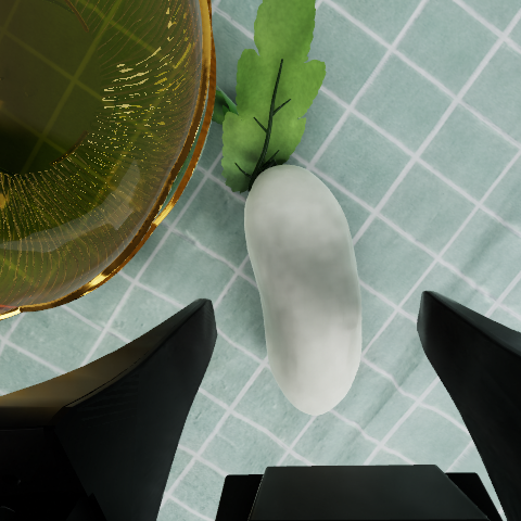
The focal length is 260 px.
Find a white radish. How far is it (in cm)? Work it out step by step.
Location: (308, 229)
Edges: (257, 15), (318, 415)
Size in pixels = √((318 − 257)² + (415 − 15)²) = 405 px
Real size ≈ 16.2 cm
Depth = focal length × real size / size in pixels = 260 × 16.2 / 405 = 10.4 cm
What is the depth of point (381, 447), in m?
0.17
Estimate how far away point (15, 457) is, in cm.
4.7
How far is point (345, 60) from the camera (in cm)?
14.4
